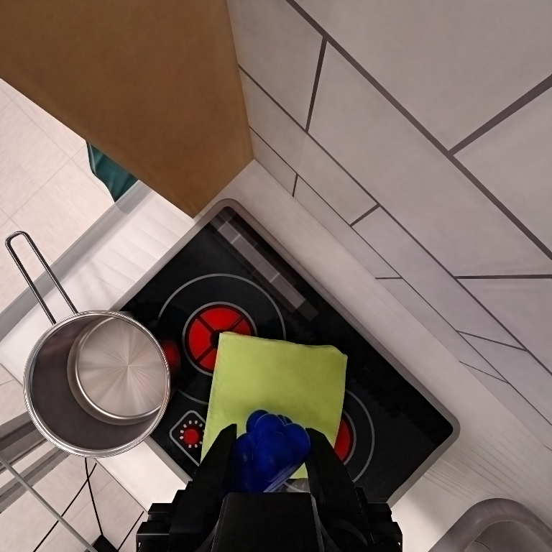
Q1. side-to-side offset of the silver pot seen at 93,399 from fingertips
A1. left by 14.4 centimeters

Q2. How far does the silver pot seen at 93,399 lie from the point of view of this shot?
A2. roughly 15.8 centimeters

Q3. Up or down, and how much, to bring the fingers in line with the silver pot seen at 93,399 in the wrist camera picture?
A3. up by 0.3 centimeters

